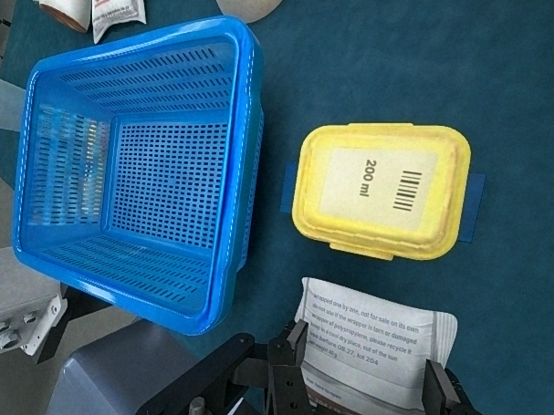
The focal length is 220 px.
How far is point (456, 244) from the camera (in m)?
0.198
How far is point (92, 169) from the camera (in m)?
0.348
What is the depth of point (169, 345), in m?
0.463
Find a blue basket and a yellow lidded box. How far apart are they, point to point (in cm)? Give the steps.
Blue basket: pixel (129, 277), depth: about 24.1 cm
Yellow lidded box: pixel (399, 205), depth: about 12.1 cm
Difference in the image plane: about 24.7 cm
Depth difference = 24.1 - 12.1 = 12.0 cm
Straight-line distance = sqrt(difference in the image plane^2 + depth difference^2) = sqrt(24.7^2 + 12.0^2) = 27.5 cm
